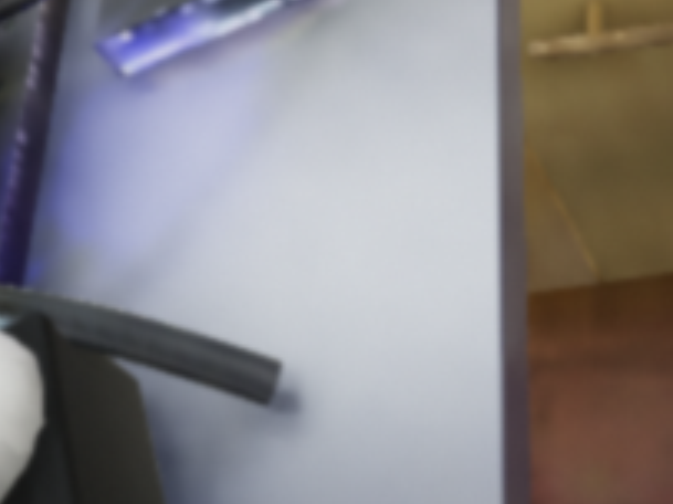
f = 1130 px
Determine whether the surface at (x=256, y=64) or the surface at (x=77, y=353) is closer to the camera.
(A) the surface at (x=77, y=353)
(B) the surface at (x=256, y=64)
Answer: A
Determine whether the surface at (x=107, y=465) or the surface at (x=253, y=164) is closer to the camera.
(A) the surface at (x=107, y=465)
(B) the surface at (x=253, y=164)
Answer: A
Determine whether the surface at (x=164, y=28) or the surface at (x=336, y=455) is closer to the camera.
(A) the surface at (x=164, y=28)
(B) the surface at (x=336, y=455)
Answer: B
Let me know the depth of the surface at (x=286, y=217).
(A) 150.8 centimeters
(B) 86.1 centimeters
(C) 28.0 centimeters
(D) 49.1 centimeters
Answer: C
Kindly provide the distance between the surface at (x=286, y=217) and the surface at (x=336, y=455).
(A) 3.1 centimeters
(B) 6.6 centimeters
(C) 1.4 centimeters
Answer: B
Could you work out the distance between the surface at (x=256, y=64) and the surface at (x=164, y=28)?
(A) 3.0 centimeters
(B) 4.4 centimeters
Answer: A
